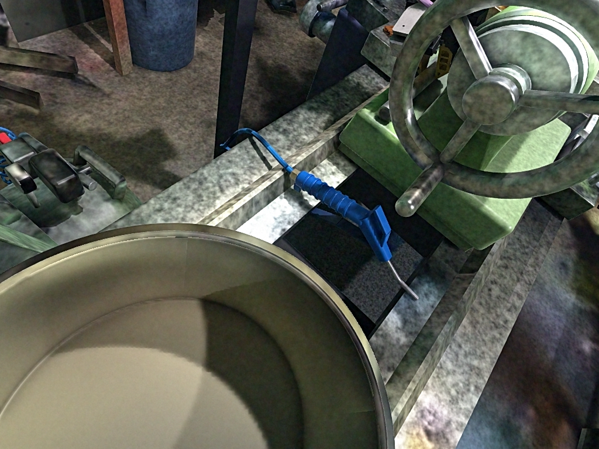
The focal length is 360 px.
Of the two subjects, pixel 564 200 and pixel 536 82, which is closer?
pixel 536 82

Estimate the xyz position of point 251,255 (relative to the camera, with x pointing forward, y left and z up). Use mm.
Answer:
(283, 37, -24)

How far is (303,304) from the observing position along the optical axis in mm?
295

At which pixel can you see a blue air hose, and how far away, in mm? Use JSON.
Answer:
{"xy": [277, 156], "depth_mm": 493}

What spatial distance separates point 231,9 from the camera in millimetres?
697

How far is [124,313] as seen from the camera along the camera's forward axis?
34.8cm

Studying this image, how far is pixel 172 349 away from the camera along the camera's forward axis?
0.343 metres

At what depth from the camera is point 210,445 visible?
31.2 centimetres

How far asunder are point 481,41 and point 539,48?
46mm

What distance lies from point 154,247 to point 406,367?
0.310 metres

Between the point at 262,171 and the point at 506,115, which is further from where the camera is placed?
the point at 262,171

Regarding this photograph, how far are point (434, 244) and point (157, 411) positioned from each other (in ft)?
2.196

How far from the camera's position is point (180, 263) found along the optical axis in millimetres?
305

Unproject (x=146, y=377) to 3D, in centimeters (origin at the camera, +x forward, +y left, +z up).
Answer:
(32.6, 13.7, -13.7)

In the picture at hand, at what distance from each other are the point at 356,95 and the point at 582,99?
400mm

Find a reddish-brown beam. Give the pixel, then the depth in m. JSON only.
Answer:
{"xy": [119, 39], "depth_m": 1.361}

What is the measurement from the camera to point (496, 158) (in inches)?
20.05

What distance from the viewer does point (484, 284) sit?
0.512 meters

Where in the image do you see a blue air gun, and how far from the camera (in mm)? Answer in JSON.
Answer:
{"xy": [367, 235], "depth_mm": 447}

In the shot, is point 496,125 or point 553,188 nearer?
point 553,188
